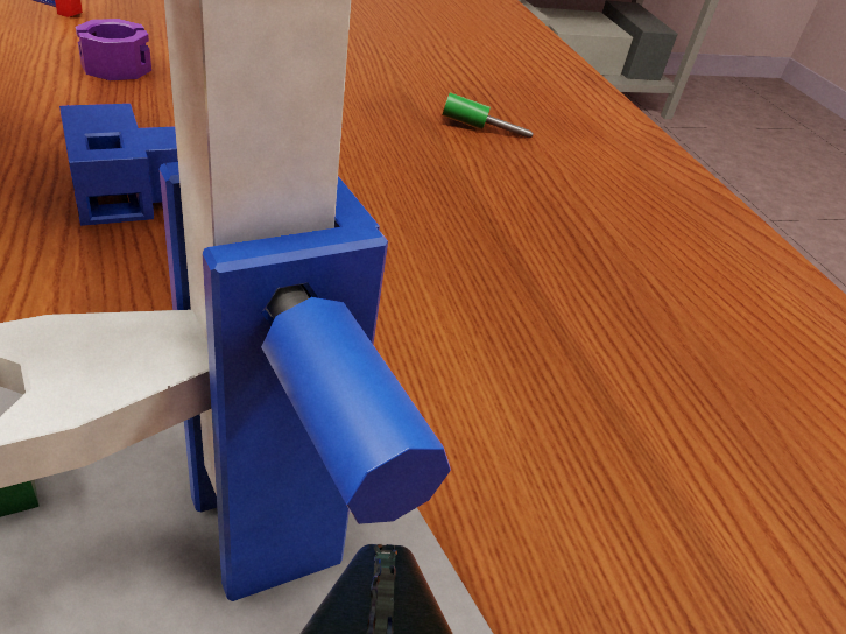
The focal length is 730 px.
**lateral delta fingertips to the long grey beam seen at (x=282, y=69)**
19 mm to the left

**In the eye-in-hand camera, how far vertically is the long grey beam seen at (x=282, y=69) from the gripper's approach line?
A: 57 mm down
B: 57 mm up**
B: 57 mm up

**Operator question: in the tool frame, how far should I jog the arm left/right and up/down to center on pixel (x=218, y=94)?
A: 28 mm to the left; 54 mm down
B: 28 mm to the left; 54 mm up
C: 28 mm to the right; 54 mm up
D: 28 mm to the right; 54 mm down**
B: 28 mm to the left; 54 mm up

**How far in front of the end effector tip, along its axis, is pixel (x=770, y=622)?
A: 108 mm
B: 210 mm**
A: 108 mm

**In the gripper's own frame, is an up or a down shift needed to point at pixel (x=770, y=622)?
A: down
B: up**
A: down

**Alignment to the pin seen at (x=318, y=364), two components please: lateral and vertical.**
12 mm to the left; 14 mm up

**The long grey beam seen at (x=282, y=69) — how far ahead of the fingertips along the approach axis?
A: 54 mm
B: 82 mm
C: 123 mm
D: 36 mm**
A: 54 mm

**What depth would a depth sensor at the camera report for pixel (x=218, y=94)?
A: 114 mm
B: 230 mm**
A: 114 mm

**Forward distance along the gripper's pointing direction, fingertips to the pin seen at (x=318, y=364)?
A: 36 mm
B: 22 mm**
A: 36 mm

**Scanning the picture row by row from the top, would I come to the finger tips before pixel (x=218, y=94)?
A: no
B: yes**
A: no

